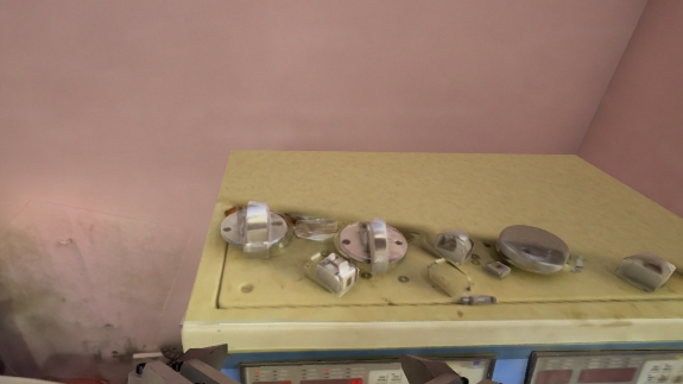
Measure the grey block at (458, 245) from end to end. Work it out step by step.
Physical span: about 4.1 cm
Edges: (441, 233), (471, 254)
Apparent span = sqrt((471 - 441)^2 + (254 - 233)^2) = 37 px
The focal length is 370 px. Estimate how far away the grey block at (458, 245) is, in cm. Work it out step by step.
Distance from the camera = focal length * physical span / apparent span = 370 * 4.1 / 37 = 41.0 cm
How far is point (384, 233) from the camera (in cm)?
42.8
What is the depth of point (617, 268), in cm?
42.1
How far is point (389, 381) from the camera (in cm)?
38.1
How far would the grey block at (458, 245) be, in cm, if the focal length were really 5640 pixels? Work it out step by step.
Distance from the camera = focal length * physical span / apparent span = 5640 * 4.1 / 37 = 625.0 cm
